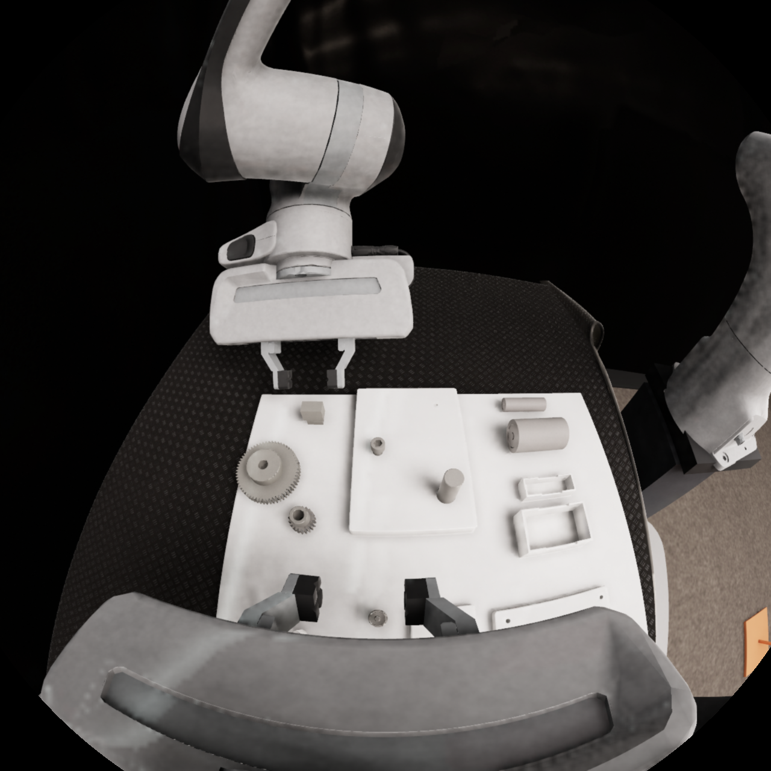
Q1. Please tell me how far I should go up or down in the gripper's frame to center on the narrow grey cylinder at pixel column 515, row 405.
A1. up by 0.062 m

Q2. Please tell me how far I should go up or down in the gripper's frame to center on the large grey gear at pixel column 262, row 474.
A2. up by 0.009 m

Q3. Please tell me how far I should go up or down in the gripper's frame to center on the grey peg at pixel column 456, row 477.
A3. up by 0.020 m

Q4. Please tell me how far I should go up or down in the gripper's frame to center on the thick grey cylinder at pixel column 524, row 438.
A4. up by 0.037 m

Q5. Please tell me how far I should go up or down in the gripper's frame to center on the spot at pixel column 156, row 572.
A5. down by 0.087 m

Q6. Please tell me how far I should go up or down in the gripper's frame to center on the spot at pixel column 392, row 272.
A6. up by 0.188 m

